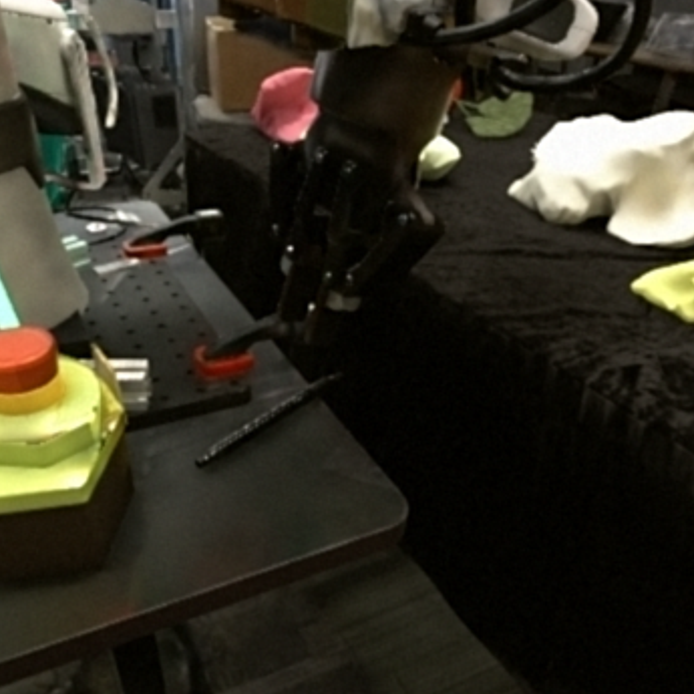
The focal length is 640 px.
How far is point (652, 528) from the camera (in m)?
0.413
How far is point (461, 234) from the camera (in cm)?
63.3
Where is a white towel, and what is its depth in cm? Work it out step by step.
Pixel: (664, 200)
Opposite edges: (638, 121), (638, 242)
Size in the image = 242 - 121 = 121 px
Actual size: about 12.2 cm
Distance = focal length * actual size / size in the image = 640 * 12.2 / 121 = 64.5 cm
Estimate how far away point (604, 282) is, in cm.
55.3
